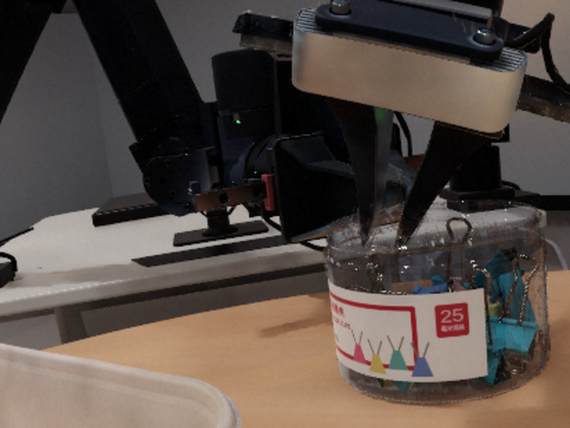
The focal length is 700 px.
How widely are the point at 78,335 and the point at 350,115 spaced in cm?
59.6

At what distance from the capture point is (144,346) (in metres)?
0.407

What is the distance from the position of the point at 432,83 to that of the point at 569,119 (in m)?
0.103

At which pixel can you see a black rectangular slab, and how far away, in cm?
[116, 212], 107.4 cm

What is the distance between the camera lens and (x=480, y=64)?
20.7cm

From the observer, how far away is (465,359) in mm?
264

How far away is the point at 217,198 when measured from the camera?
38.6 cm

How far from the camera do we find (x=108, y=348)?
413mm

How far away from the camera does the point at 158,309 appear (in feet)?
2.635

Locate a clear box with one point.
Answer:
(428, 338)

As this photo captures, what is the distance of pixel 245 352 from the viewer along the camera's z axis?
37.2cm

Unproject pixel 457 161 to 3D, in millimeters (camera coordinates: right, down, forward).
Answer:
(73, -23, 291)

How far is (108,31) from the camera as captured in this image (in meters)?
0.515

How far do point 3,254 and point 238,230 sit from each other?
273 millimetres

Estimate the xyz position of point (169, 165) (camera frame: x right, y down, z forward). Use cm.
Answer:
(-8.4, -3.6, 50.5)
